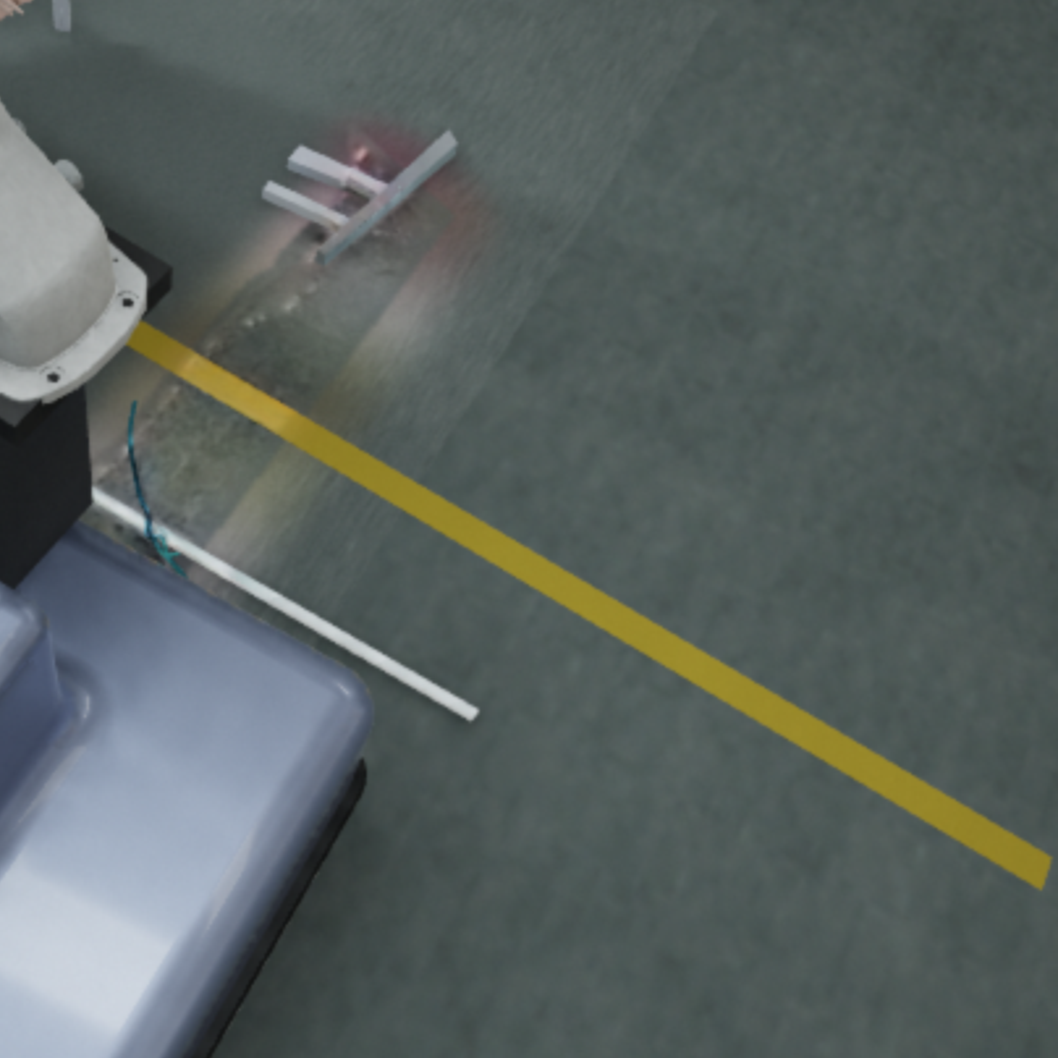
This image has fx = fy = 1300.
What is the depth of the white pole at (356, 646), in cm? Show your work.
Actual span ≈ 45.7 cm
Opposite edges: (152, 528), (473, 714)
Span in pixels = sqrt((473 - 152)^2 + (714 - 528)^2) = 371 px
Distance = focal length * actual span / span in pixels = 1300 * 45.7 / 371 = 160.1 cm
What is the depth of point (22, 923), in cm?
104.8
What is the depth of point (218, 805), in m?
1.115
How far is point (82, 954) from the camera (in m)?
1.044
